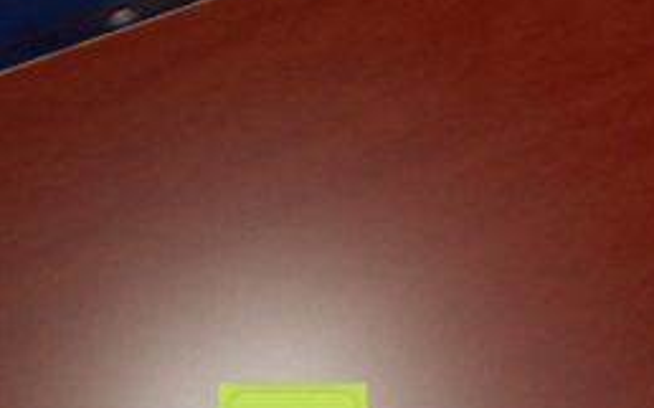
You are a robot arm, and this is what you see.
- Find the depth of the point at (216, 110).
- Approx. 272 millimetres.
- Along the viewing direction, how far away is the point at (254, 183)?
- Approx. 260 millimetres.
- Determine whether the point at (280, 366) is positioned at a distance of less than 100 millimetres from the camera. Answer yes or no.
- No.
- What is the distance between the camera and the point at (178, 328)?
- Approx. 236 millimetres.
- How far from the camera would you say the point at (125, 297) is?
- Approx. 239 millimetres.
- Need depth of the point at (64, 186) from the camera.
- Approx. 255 millimetres.
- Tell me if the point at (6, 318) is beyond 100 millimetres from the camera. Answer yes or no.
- Yes.
